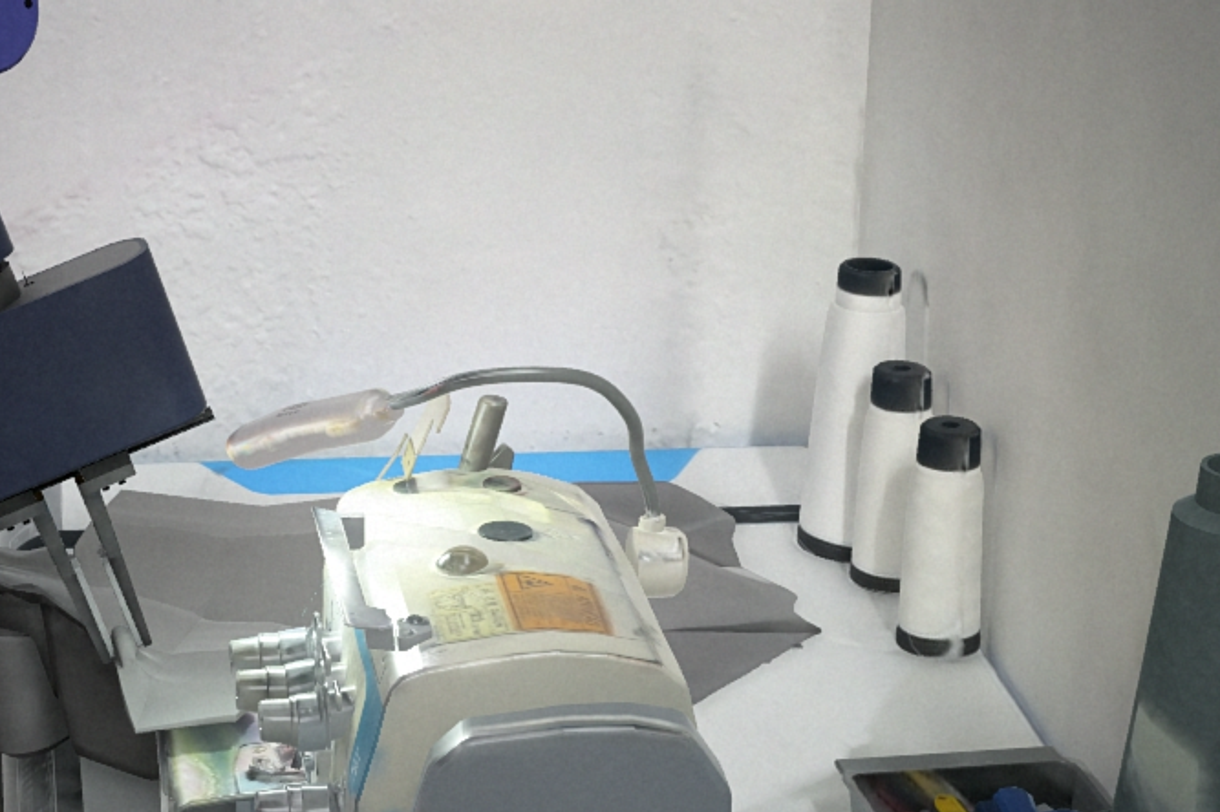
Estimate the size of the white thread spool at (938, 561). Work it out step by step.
True size: about 13.6 cm
Endpoints: (937, 658), (942, 415)
Size in the image = sqrt((942 - 937)^2 + (658 - 415)^2) = 243 px
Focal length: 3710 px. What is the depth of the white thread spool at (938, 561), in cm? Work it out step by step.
Distance from the camera = focal length * true size / size in the image = 3710 * 13.6 / 243 = 207.6 cm
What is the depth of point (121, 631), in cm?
175.7
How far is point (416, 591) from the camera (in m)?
1.529
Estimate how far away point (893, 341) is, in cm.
216.6
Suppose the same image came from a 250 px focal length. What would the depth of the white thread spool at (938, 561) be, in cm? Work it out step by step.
Distance from the camera = focal length * true size / size in the image = 250 * 13.6 / 243 = 14.0 cm
